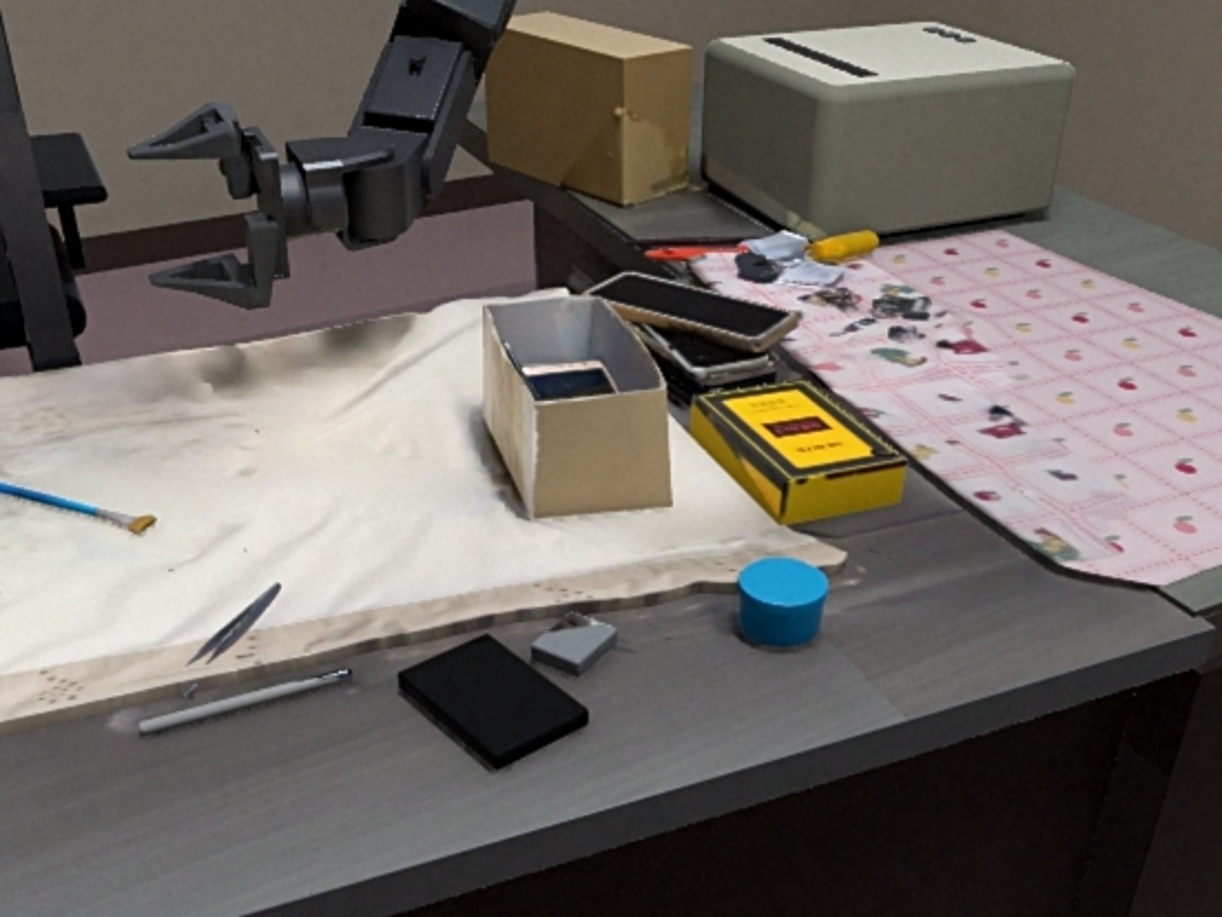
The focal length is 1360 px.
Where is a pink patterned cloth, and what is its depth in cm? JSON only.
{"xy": [1030, 333], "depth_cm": 126.5}
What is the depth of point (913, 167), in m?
1.433
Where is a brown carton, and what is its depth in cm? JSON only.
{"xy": [556, 74], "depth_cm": 155.8}
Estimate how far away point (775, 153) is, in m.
1.455
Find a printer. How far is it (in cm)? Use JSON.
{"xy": [784, 109], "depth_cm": 142.0}
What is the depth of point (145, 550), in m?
0.925
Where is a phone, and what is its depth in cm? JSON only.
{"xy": [753, 324], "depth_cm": 114.2}
